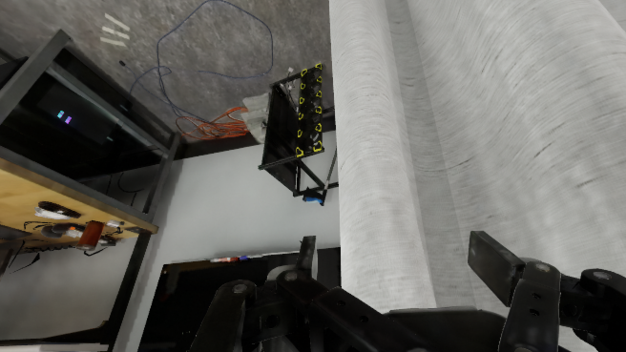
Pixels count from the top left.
To reach pixel (x=359, y=287), the hand has to go left.
To reach pixel (x=538, y=116), the hand has to go right.
The distance between the lens and pixel (x=538, y=116) is 22.7 centimeters.
Pixel (x=359, y=287) lies ahead of the gripper tips, along the gripper axis, by 2.4 centimeters.
The straight-line distance between the gripper tips and pixel (x=371, y=149) is 10.1 centimeters.
